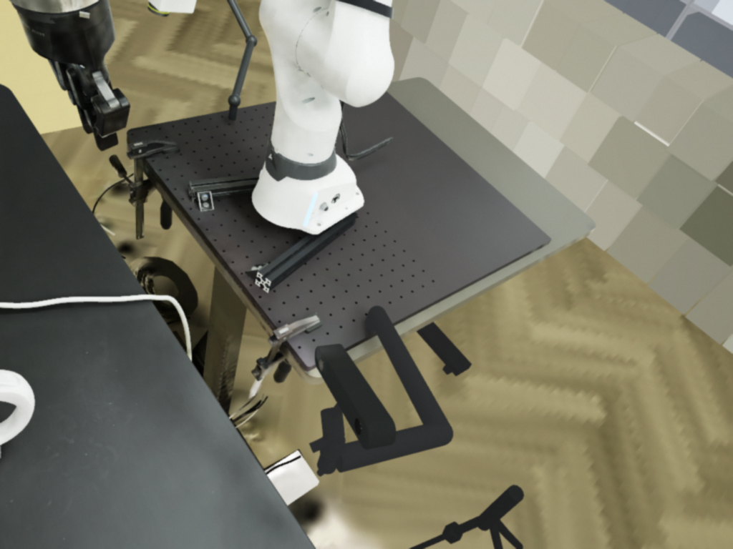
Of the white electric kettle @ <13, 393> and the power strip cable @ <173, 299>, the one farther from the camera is the power strip cable.
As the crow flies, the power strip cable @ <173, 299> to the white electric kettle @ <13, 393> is 37.6 cm.
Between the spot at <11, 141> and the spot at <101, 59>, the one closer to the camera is the spot at <101, 59>.
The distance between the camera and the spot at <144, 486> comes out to 82.0 cm.
